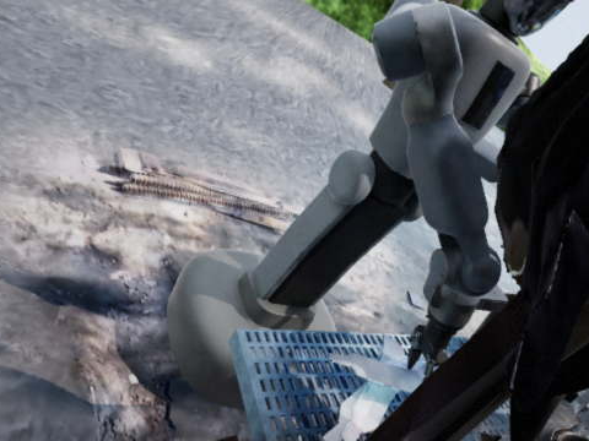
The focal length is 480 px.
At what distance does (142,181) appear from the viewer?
6.892ft

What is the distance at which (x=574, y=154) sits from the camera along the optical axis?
0.40 metres

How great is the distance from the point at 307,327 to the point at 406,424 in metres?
1.02

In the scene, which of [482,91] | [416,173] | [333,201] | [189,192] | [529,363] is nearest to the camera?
[529,363]

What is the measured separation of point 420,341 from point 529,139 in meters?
0.48

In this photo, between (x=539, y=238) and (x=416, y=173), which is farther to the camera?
(x=416, y=173)

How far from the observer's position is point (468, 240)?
2.300ft

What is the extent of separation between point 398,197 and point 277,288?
0.47m

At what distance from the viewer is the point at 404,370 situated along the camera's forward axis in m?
0.94

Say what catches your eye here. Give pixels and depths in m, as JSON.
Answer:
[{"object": "blue metal grate", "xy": [254, 395], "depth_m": 0.797}, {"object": "curved metal strip", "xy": [377, 369], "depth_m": 0.899}, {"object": "ribbed bar", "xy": [174, 185], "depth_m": 2.179}]

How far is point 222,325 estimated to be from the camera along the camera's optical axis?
1420 millimetres

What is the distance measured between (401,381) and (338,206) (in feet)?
1.62

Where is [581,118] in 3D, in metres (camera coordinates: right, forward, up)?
(0.254, 0.407, 0.091)

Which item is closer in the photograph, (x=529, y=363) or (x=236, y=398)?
(x=529, y=363)

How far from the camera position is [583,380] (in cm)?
56.5

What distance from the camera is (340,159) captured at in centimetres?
122.0

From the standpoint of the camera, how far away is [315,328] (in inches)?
63.42

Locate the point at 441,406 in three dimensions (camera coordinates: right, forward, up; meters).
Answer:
(0.159, 0.508, -0.202)
